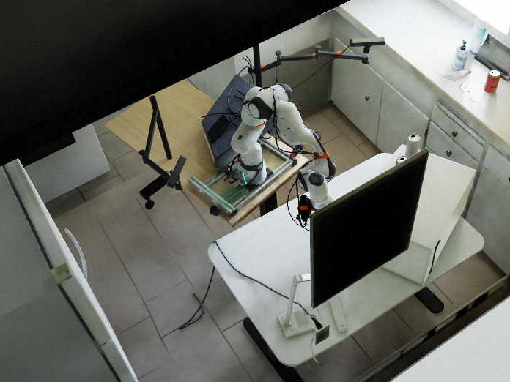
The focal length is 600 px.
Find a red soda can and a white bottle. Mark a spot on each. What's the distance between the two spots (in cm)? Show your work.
Red soda can: pixel (493, 81), depth ≈ 317.7 cm
White bottle: pixel (479, 27), depth ≈ 331.5 cm
Difference in the image plane ≈ 33.3 cm
Depth difference = 331.5 − 317.7 = 13.8 cm
Straight-line distance = √(difference in the image plane² + depth difference²) = √(33.3² + 13.8²) = 36.0 cm
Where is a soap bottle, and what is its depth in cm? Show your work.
Pixel: (461, 49)
Edges: (457, 69), (464, 40)
Apparent size = √((464 − 457)² + (69 − 40)²) = 30 px
Real size ≈ 17.2 cm
Depth = focal length × real size / apparent size = 600 × 17.2 / 30 = 344.0 cm
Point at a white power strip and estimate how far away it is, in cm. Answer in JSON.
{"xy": [340, 323], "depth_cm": 268.5}
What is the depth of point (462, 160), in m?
3.430
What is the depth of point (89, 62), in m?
1.130
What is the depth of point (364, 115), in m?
4.232
